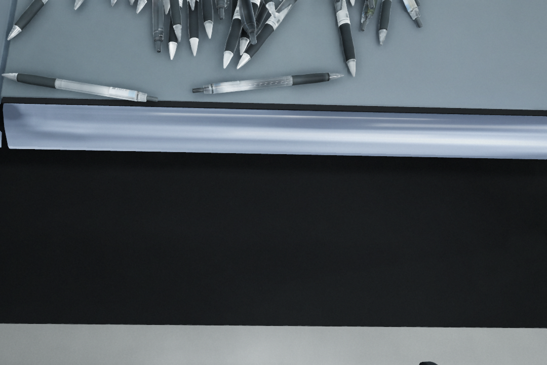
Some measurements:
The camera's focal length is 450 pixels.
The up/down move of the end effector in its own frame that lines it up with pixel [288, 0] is 8.5 centimeters up.
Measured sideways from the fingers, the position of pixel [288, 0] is 7.7 centimeters right.
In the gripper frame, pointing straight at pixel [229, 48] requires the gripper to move up.
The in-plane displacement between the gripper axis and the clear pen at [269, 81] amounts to 5.4 centimeters right and 1.6 centimeters up.
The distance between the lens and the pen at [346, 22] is 43.4 centimeters.
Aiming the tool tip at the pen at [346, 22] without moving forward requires 13.1 centimeters right and 6.5 centimeters up.
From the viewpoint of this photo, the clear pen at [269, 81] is 41.3 centimeters away.
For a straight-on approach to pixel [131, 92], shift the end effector 6.9 centimeters left and 0.9 centimeters up.
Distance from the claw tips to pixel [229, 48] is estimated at 34.0 centimeters.
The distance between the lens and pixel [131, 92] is 40.3 centimeters.
